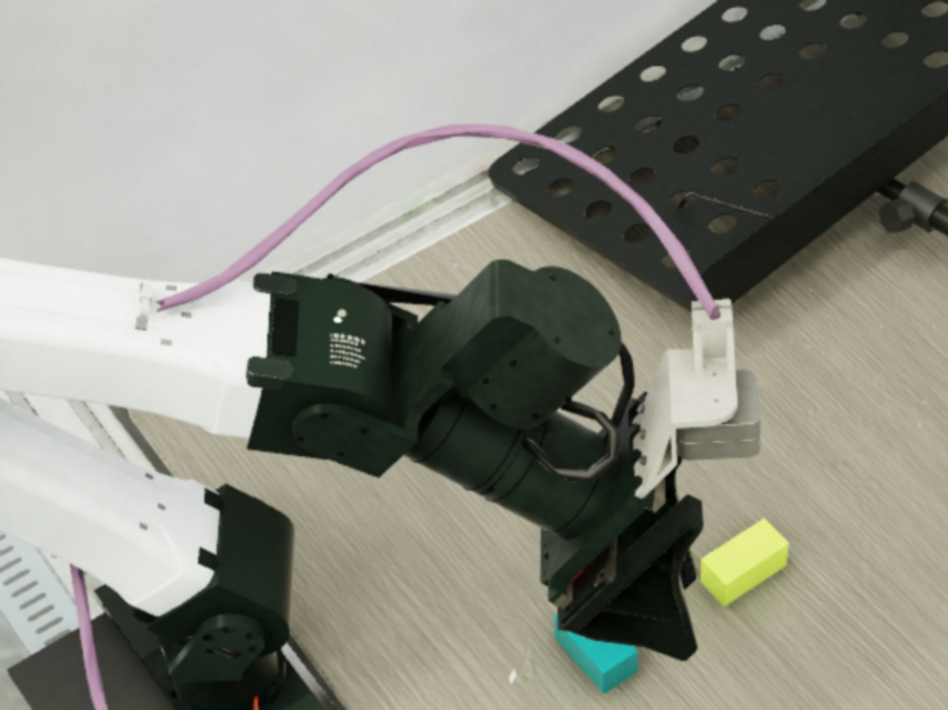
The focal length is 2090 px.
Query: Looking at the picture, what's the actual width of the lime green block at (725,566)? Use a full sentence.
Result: Edge to edge, the lime green block at (725,566) spans 0.03 m.
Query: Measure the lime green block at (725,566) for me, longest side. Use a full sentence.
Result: The length of the lime green block at (725,566) is about 0.06 m.
